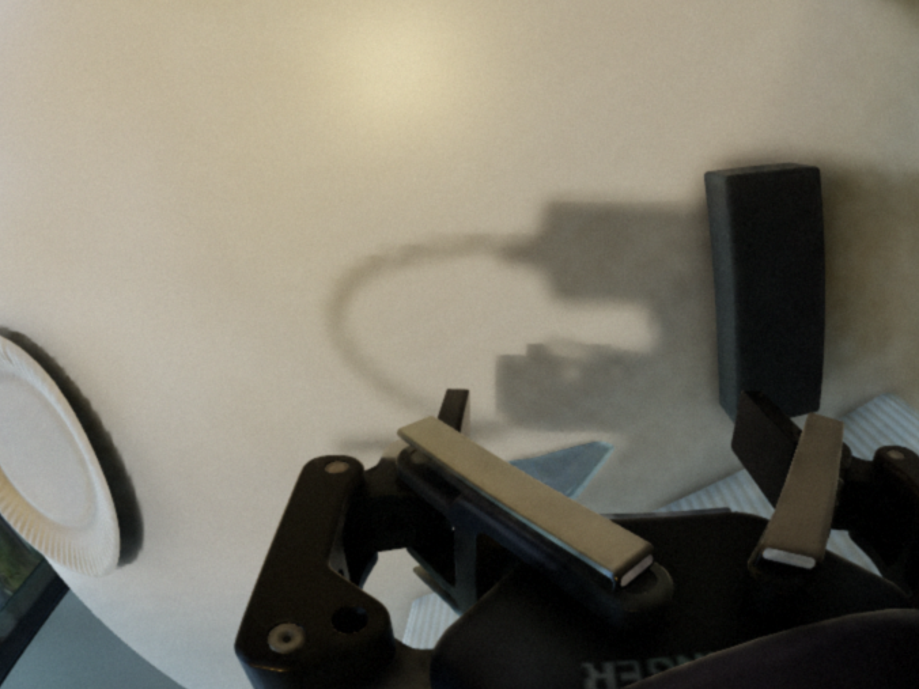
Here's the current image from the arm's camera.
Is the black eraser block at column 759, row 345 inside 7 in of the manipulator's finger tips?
yes
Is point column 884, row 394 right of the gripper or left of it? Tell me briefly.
Hmm, right.
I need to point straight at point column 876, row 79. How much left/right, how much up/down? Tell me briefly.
It needs 6.2 in right and 5.5 in up.
